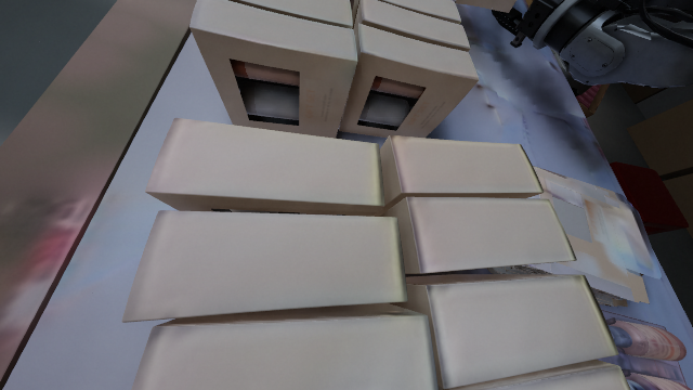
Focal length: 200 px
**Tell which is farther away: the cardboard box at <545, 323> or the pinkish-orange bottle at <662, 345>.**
pinkish-orange bottle

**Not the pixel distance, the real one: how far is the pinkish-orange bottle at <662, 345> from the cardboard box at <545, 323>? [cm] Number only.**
23.5

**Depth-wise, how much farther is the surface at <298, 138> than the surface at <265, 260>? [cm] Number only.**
2.2

